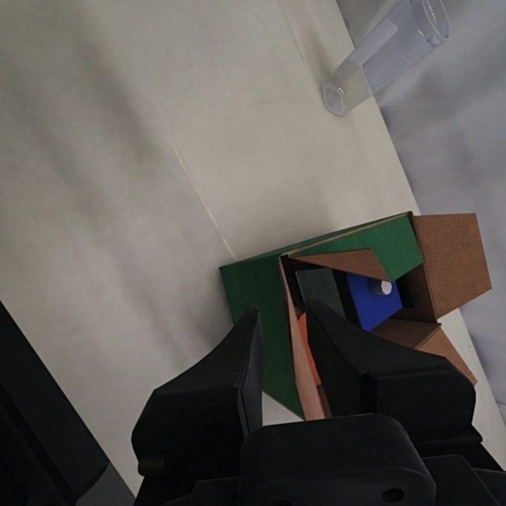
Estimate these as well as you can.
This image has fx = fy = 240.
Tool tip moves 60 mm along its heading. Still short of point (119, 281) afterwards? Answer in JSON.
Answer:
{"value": true}
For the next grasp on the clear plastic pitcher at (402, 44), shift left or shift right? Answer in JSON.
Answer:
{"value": "right"}
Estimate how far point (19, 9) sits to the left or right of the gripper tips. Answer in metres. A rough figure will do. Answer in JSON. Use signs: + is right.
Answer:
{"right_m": -0.24}
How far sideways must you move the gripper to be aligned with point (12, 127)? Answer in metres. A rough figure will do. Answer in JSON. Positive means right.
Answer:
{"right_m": -0.23}
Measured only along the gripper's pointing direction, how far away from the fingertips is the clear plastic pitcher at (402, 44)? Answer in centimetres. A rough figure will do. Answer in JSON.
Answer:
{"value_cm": 28}
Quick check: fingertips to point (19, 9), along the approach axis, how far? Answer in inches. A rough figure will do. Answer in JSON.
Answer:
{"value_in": 7}
